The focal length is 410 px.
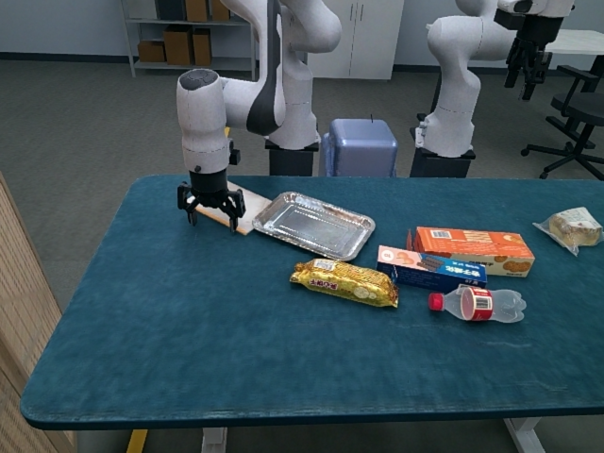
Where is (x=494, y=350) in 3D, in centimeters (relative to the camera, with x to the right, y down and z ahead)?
(33.1, 21.4, 70.5)

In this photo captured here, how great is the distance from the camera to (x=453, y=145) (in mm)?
1275

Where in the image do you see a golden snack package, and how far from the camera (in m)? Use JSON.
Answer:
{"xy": [344, 276], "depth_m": 0.766}

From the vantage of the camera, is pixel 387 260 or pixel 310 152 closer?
pixel 387 260

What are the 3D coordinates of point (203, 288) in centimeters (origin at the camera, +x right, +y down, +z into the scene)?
(-19.1, 12.0, 79.2)

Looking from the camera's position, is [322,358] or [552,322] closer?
[322,358]

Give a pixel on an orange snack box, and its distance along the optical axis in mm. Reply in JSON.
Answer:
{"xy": [502, 246], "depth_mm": 858}

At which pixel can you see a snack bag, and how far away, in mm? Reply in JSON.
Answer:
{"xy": [573, 236], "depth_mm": 926}

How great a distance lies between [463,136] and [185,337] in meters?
1.021

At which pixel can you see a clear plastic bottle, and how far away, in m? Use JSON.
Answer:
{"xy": [492, 300], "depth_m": 0.726}

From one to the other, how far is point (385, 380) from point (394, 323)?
0.123 meters

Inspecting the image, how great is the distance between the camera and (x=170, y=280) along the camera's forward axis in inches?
31.66

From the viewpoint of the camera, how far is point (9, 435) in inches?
33.07

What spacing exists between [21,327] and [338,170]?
980mm

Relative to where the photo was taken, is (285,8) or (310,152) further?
(310,152)

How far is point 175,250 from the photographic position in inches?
34.55

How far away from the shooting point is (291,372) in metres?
0.653

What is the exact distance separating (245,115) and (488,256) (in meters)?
0.562

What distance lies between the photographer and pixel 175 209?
0.999 metres

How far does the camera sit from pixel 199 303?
29.94 inches

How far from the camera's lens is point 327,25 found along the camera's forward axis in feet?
3.511

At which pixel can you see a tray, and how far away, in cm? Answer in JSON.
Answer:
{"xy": [318, 231], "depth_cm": 95.1}
